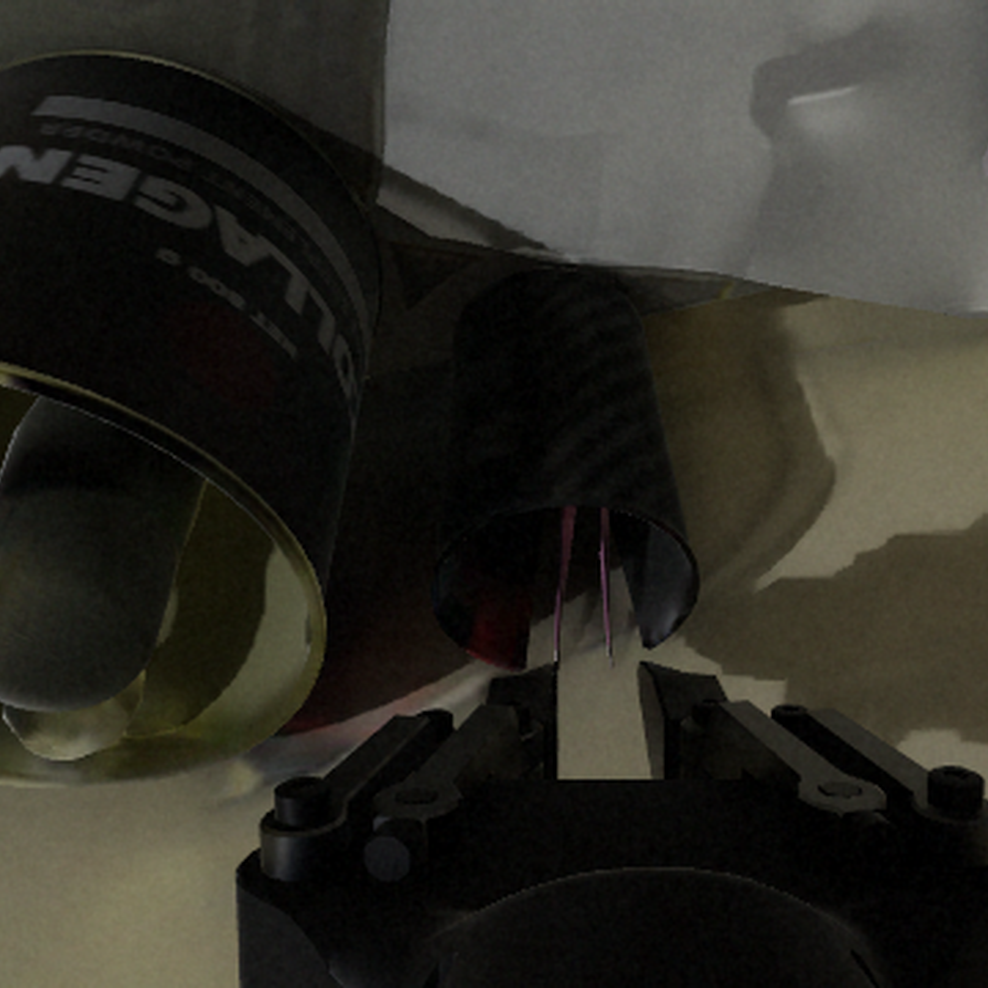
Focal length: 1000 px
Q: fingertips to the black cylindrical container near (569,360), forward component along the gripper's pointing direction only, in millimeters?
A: Approx. 46 mm.
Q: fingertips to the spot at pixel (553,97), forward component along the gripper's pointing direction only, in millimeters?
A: Approx. 56 mm.
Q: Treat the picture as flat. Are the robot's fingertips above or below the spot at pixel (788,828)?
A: Above.
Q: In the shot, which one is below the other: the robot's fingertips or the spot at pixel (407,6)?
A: The robot's fingertips.
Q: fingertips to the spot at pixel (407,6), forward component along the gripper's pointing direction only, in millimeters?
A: Approx. 41 mm.
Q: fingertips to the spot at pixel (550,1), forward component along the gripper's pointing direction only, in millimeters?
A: Approx. 41 mm.
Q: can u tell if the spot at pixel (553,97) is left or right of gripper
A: Left.
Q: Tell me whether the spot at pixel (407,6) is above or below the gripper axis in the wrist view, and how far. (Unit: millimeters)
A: Up 163 mm.
